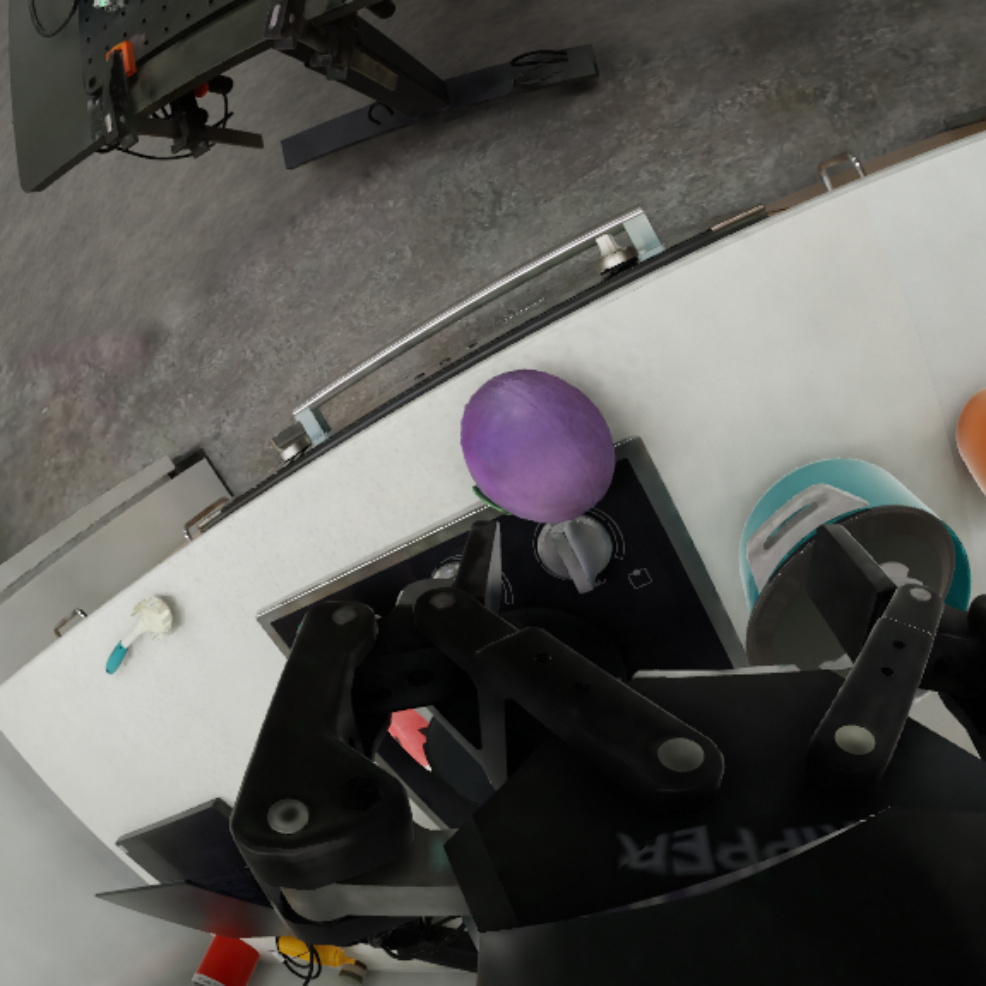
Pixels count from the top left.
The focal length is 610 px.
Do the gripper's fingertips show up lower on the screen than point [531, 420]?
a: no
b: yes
b: yes
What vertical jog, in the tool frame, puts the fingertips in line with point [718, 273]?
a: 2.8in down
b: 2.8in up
b: 2.8in up
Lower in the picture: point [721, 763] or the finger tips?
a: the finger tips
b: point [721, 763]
b: point [721, 763]
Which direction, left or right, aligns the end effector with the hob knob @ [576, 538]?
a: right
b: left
b: left
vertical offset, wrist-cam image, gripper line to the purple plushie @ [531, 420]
0.2in up
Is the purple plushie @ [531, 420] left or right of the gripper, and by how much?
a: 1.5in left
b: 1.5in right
a: 1.5in left
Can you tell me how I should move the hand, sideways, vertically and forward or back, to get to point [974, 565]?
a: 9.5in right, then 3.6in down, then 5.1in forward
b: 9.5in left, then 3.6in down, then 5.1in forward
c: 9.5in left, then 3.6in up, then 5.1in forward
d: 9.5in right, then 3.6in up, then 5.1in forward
a: 9.5in right, then 3.6in down, then 5.1in forward
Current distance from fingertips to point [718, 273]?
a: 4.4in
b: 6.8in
b: 6.8in
